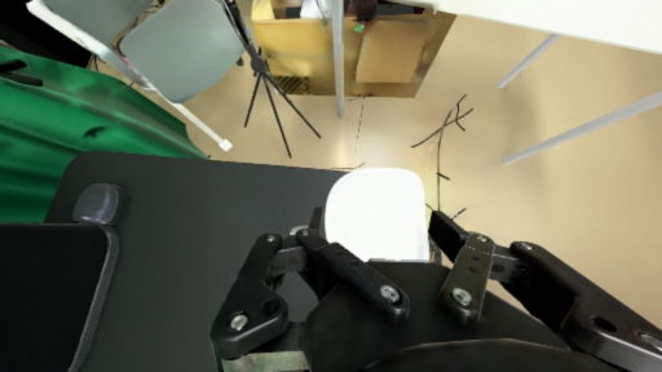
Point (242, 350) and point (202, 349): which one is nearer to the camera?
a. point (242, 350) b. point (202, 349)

a

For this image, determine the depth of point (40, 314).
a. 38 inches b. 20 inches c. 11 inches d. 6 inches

c

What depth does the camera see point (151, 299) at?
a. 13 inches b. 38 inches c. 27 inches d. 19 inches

a

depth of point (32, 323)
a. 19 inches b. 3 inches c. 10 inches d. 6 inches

c

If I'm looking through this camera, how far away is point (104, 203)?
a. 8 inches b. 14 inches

b

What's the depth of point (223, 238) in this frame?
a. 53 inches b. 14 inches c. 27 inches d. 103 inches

b

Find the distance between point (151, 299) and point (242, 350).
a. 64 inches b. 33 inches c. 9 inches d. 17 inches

d

